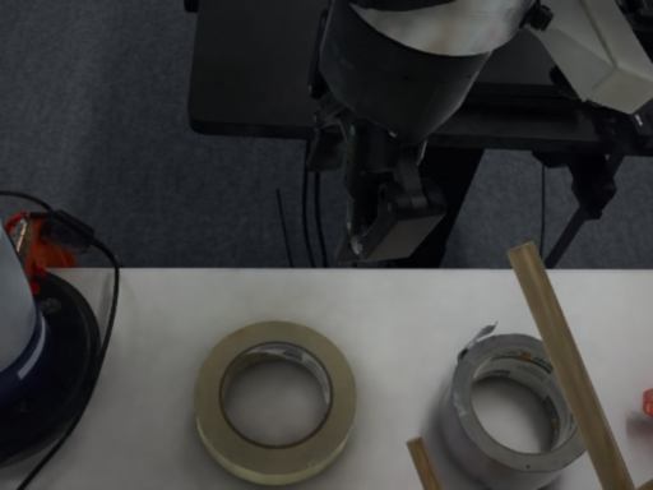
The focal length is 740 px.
Estimate the distance that separates the grey tape roll at (x=519, y=468) and the surface at (x=480, y=468). Use a full sentence.
Taking depth into account, the grey tape roll at (x=519, y=468) and the surface at (x=480, y=468) are 33 millimetres apart.
Estimate the camera's range to the beige masking tape roll at (x=209, y=423). Use a full sentence.
The z-distance from the camera to the beige masking tape roll at (x=209, y=423) is 509 millimetres.
How far away does the wooden stand at (x=551, y=334) sit from the point where this was shot? Use a full sentence.
Relative to the camera, the wooden stand at (x=551, y=334) sits at a depth of 221 millimetres.
The grey tape roll at (x=519, y=468) is how far from the camera? Use a full sentence.
Along the camera's viewing axis, the grey tape roll at (x=519, y=468) is 485 millimetres out.
What is the distance between the camera and the surface at (x=401, y=439)? Use a full sentence.
The distance between the lens and the surface at (x=401, y=439) is 540 millimetres.
In three-dimensional space, how far apart are the beige masking tape roll at (x=209, y=423) and the wooden stand at (x=551, y=334)? Use a full sentence.
The 3D distance between the beige masking tape roll at (x=209, y=423) and the wooden stand at (x=551, y=334) comes to 338 millimetres.
What's the distance from my viewpoint to the surface at (x=634, y=448)? Use a full sentence.
Looking through the camera, the surface at (x=634, y=448) is about 552 millimetres away.
Say which is nearer to the lens: the surface at (x=480, y=468) or the surface at (x=271, y=133). Use a full sentence.
Of the surface at (x=480, y=468) and the surface at (x=271, y=133), the shallower in depth is the surface at (x=480, y=468).
